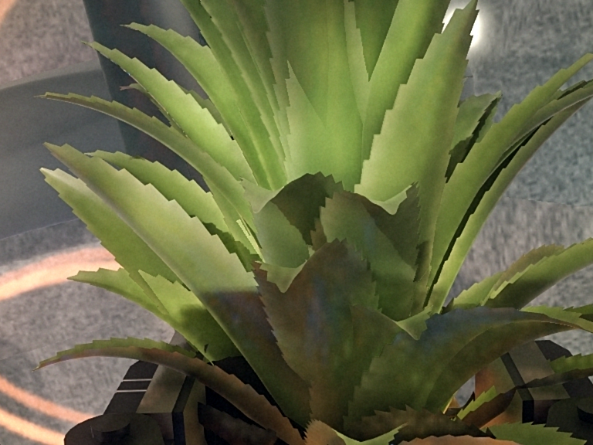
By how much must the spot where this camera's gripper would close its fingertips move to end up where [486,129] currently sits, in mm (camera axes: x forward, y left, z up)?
(9, -26, 45)

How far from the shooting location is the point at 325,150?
0.392 ft

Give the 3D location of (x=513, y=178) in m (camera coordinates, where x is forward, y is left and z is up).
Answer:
(0.130, -0.032, 0.007)

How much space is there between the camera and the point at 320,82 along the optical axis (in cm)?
11.2

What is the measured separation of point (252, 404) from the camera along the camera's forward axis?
13.3 cm

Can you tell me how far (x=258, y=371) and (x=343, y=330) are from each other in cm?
2.5

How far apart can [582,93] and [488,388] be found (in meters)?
0.05

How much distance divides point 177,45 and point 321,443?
6.9 centimetres

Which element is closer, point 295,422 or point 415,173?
point 415,173

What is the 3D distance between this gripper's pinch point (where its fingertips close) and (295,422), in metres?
0.02

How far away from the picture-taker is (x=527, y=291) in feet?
0.41

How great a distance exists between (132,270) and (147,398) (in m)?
0.02

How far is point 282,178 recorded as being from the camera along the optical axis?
143 millimetres

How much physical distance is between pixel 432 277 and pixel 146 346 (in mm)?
44

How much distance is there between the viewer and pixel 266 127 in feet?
0.45

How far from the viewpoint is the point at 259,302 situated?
0.12m

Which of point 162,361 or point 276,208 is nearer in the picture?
point 276,208

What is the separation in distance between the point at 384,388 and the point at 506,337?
0.02m

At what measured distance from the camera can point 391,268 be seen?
109mm

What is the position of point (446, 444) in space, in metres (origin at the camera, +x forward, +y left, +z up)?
(0.110, -0.019, -0.028)

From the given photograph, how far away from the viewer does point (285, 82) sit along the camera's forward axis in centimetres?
11.5

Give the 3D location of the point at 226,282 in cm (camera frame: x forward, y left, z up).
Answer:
(12.2, 1.0, -0.8)

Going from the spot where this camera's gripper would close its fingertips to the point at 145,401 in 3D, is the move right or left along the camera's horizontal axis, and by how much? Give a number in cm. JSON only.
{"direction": "left", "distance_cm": 3.0}
